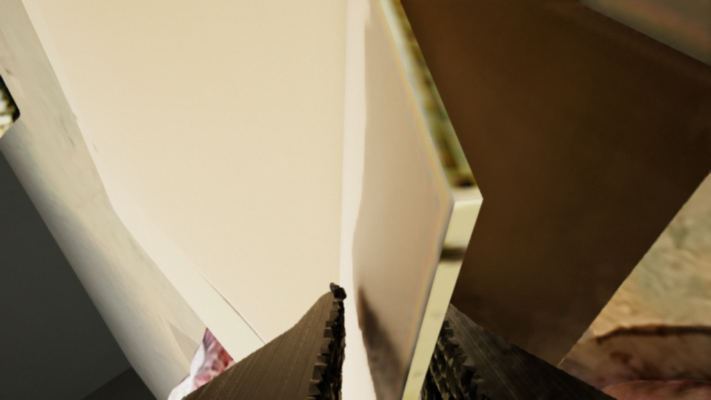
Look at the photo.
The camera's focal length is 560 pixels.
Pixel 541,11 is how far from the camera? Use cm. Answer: about 8.6 centimeters
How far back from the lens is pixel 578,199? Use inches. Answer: about 3.9 inches
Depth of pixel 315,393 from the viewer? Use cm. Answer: about 8.0 centimeters
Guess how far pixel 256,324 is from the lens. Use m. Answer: about 0.309 meters
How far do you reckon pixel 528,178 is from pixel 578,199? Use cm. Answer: about 1.0 centimeters
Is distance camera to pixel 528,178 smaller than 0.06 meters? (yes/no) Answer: no
